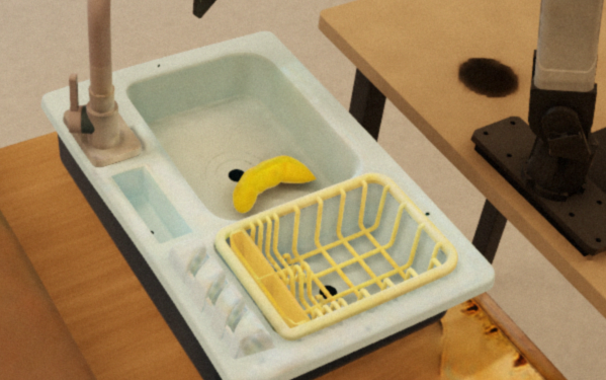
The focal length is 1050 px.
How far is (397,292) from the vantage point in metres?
0.862

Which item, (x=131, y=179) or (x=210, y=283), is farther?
(x=131, y=179)

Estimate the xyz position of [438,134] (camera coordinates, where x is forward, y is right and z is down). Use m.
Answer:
(1.185, 0.154, -0.063)

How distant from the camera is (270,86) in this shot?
3.582 ft

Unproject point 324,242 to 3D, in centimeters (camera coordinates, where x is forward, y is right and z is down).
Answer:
(97.5, 2.0, 4.9)

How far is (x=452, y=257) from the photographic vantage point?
895 millimetres

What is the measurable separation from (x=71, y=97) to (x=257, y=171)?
19.2cm

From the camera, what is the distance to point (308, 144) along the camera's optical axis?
3.473ft

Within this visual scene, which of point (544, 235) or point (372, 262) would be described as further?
point (544, 235)

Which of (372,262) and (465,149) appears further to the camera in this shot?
(465,149)

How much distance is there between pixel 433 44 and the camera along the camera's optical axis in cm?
130.5

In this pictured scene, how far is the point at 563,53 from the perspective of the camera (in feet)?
3.218

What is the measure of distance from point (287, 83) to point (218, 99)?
88 millimetres

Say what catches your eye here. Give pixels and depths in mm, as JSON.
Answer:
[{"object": "yellow banana", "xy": [264, 179], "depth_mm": 1002}, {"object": "yellow dish rack", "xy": [266, 284], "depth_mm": 867}]

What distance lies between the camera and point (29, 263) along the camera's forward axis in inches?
32.89

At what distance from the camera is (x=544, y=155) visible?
1.075 metres

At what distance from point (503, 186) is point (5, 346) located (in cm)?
57.5

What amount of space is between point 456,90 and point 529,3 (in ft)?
0.762
